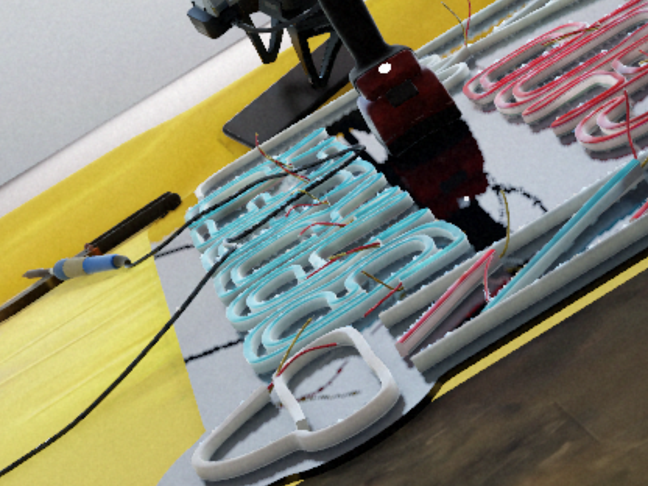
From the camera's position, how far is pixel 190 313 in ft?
5.33

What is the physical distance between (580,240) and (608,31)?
20.54 inches

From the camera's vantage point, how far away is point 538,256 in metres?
1.19

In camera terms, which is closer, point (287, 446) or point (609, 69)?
point (287, 446)

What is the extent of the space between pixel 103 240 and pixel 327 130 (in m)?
0.26

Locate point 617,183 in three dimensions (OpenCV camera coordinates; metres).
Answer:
(0.162, -0.033, 1.237)

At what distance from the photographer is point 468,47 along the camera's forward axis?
200.2cm

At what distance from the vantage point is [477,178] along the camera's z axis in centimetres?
150.2

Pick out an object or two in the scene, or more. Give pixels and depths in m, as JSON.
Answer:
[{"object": "blue soldering iron", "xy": [75, 265], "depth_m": 2.098}, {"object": "red black cordless drill", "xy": [401, 114], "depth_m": 1.733}, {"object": "soldering iron cable", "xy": [114, 385], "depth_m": 1.529}]

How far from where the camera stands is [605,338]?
3.414ft

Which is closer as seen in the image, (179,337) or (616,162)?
(616,162)

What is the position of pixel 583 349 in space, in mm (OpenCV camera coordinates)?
(121, 50, 1044)

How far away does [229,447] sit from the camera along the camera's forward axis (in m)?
1.21

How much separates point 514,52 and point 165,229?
0.41 meters

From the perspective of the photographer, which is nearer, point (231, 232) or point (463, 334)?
point (463, 334)

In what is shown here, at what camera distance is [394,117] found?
173.3 cm

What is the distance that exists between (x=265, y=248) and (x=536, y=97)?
0.757 ft

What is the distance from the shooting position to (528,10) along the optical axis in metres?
2.02
